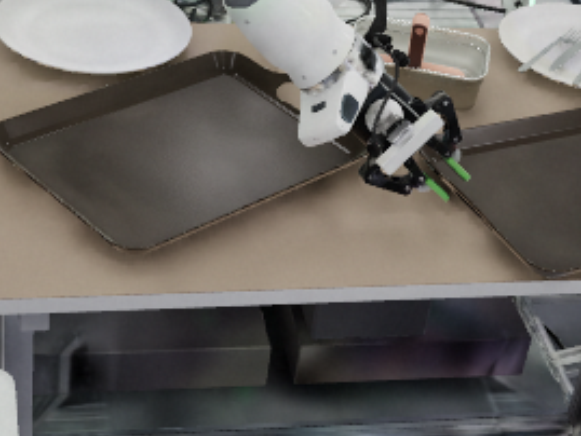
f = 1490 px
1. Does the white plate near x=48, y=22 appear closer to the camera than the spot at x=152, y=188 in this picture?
no
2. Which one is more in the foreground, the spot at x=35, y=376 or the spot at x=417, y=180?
the spot at x=417, y=180
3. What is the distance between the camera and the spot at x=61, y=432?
2.46 m
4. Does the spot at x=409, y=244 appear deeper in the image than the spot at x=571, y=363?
no
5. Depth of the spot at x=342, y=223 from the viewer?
1.71 m
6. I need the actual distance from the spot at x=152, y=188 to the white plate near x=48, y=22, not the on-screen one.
0.40 m
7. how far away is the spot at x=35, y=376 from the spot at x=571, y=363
0.99 m
